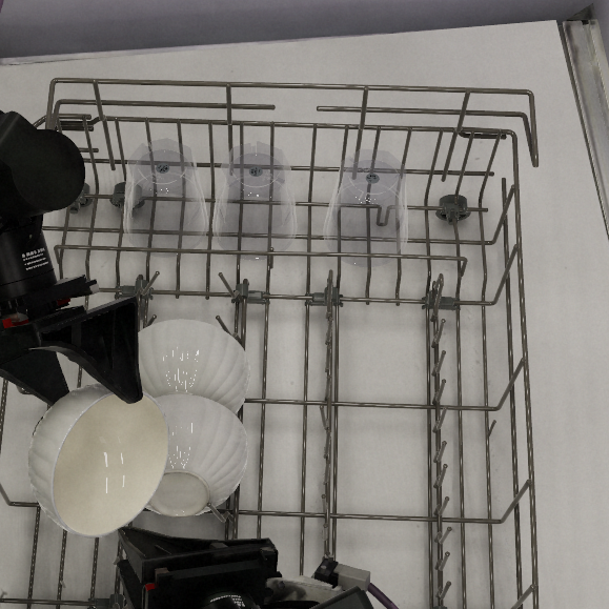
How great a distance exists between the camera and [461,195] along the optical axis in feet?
4.842

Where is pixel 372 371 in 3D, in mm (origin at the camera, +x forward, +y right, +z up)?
(1389, 67, -66)

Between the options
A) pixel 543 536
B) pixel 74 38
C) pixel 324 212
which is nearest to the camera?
pixel 543 536

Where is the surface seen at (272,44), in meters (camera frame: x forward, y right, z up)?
(1.542, -0.034, 0.283)

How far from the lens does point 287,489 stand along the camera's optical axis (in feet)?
4.380

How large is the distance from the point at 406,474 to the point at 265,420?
144mm

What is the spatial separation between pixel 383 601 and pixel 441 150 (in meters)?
0.598

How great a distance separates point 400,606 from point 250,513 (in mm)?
161

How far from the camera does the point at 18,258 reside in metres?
1.017

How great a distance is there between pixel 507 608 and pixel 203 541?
37.2cm

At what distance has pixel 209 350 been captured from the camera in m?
1.251

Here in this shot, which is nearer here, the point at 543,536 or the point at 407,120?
the point at 543,536

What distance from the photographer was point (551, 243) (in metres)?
1.458

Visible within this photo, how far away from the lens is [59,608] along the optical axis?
124.5cm

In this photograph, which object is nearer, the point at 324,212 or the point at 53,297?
the point at 53,297

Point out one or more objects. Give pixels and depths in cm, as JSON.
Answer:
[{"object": "white bowl", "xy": [108, 486], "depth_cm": 113.0}, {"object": "clear glass", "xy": [244, 207], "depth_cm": 132.2}]

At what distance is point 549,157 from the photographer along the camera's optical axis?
1.500 meters

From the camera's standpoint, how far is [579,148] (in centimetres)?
150.6
